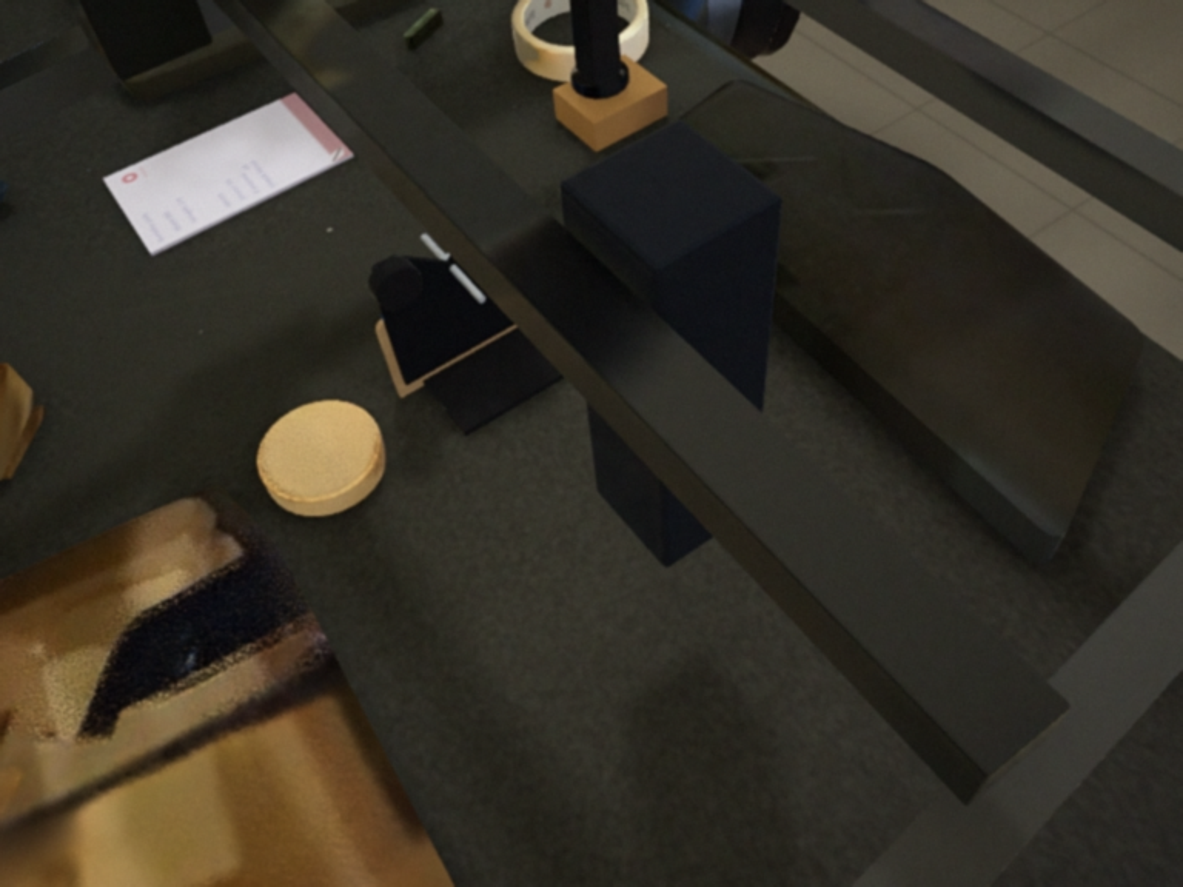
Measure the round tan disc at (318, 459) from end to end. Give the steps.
True span ~ 6.1 cm
Endpoints: (266, 486), (378, 430)
Span in pixels = sqrt((378 - 266)**2 + (486 - 430)**2) = 125 px
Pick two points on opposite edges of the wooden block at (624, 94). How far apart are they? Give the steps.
True span ~ 6.5 cm
Endpoints: (565, 124), (657, 79)
Span in pixels = sqrt((657 - 565)**2 + (124 - 79)**2) = 102 px
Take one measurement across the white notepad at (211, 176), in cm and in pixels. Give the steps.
True span ~ 13.8 cm
Endpoints: (127, 217), (323, 122)
Span in pixels = sqrt((323 - 127)**2 + (217 - 122)**2) = 218 px
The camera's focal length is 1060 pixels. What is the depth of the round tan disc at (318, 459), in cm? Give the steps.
Depth = focal length * true span / span in pixels = 1060 * 6.1 / 125 = 51.7 cm
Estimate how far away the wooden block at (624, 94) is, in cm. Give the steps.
Depth = focal length * true span / span in pixels = 1060 * 6.5 / 102 = 67.5 cm
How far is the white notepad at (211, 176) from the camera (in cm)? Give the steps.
Depth = focal length * true span / span in pixels = 1060 * 13.8 / 218 = 67.1 cm
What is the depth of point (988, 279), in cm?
55.1
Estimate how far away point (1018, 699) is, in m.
0.210
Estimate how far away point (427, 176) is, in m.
0.317
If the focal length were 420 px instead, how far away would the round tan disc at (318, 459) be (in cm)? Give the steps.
Depth = focal length * true span / span in pixels = 420 * 6.1 / 125 = 20.5 cm
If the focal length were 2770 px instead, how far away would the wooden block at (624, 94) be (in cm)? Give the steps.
Depth = focal length * true span / span in pixels = 2770 * 6.5 / 102 = 176.5 cm
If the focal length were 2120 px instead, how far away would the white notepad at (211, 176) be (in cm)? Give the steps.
Depth = focal length * true span / span in pixels = 2120 * 13.8 / 218 = 134.2 cm
